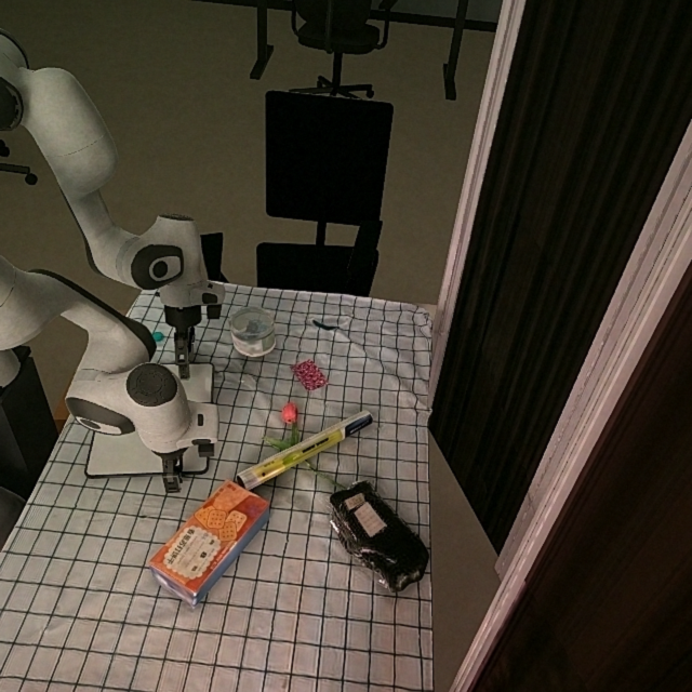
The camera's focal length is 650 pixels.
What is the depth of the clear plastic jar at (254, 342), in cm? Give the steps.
Actual size ~ 9.5 cm
Opposite edges: (233, 345), (275, 341)
Size in the image = sqrt((275 - 233)**2 + (345 - 341)**2) = 42 px
Depth = focal length * actual size / size in the image = 650 * 9.5 / 42 = 147.0 cm
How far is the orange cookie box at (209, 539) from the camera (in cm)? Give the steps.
Actual size ~ 20.5 cm
Opposite edges: (167, 590), (250, 492)
Size in the image = sqrt((250 - 167)**2 + (590 - 492)**2) = 128 px
Depth = focal length * actual size / size in the image = 650 * 20.5 / 128 = 104.1 cm
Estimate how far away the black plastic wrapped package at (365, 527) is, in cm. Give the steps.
Actual size ~ 21.3 cm
Opposite edges: (334, 493), (416, 581)
Size in the image = sqrt((416 - 334)**2 + (581 - 493)**2) = 120 px
Depth = focal length * actual size / size in the image = 650 * 21.3 / 120 = 115.4 cm
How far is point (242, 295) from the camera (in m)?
1.641
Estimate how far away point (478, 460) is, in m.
1.960
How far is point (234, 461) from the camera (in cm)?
126.2
